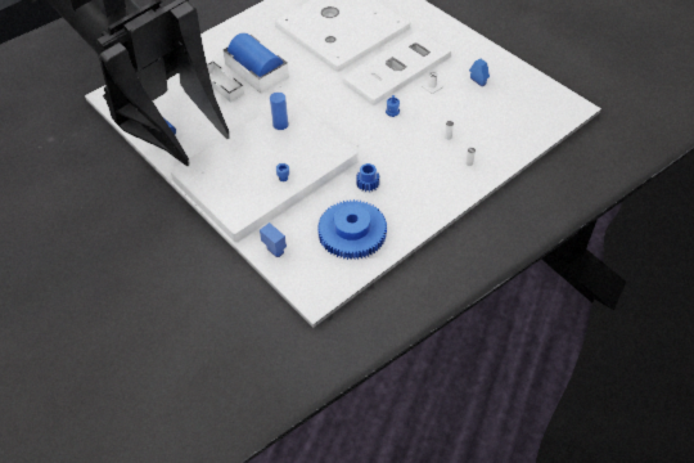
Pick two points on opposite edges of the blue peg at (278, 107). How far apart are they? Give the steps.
Actual span ≈ 3.8 cm
Edges: (277, 92), (281, 129)
Span in pixels = √((281 − 277)² + (129 − 92)²) = 37 px
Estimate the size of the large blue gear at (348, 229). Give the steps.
Actual span ≈ 6.2 cm
Edges: (317, 229), (386, 229)
Span in pixels = 386 − 317 = 69 px
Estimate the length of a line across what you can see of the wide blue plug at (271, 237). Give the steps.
Actual span ≈ 3.1 cm
Edges: (264, 226), (283, 253)
Span in pixels = √((283 − 264)² + (253 − 226)²) = 33 px
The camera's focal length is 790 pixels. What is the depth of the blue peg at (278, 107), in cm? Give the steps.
Depth = focal length × actual span ÷ span in pixels = 790 × 3.8 ÷ 37 = 81.1 cm
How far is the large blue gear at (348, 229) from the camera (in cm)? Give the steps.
Depth = focal length × actual span ÷ span in pixels = 790 × 6.2 ÷ 69 = 71.0 cm
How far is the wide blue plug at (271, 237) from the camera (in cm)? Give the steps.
Depth = focal length × actual span ÷ span in pixels = 790 × 3.1 ÷ 33 = 74.2 cm
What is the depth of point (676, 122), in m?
0.795
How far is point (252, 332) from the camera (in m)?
0.666
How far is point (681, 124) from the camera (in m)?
0.794
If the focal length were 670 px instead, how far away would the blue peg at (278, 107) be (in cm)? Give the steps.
Depth = focal length × actual span ÷ span in pixels = 670 × 3.8 ÷ 37 = 68.8 cm
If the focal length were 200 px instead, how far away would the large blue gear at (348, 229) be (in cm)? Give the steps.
Depth = focal length × actual span ÷ span in pixels = 200 × 6.2 ÷ 69 = 18.0 cm
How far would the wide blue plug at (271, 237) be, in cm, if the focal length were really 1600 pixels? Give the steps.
Depth = focal length × actual span ÷ span in pixels = 1600 × 3.1 ÷ 33 = 150.3 cm
